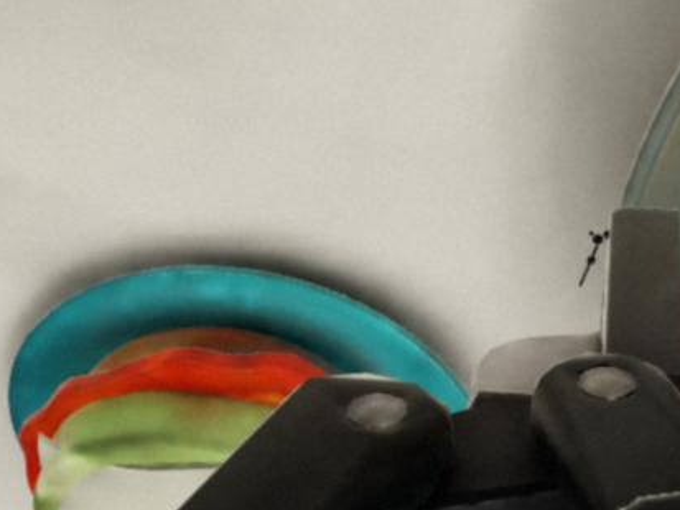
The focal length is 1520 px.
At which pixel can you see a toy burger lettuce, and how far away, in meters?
[142,415], 0.286 meters

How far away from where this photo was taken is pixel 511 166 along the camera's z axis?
10.58 inches

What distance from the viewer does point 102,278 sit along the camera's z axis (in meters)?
0.306

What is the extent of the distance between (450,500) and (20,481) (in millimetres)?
249

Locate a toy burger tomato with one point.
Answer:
(224,369)

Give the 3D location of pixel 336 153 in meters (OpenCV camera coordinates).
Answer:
(0.000, -0.018, 0.274)

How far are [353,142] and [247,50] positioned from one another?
0.082ft

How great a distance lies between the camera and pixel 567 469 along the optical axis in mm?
114

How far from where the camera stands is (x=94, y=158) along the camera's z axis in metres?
0.286

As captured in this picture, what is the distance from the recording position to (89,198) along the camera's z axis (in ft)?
0.960

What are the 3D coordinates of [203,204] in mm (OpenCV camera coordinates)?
(-25, -9, 288)

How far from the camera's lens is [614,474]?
110 millimetres

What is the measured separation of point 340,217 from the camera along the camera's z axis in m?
0.284

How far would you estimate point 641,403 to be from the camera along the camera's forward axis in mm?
119

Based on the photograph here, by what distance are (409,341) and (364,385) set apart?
0.163 m
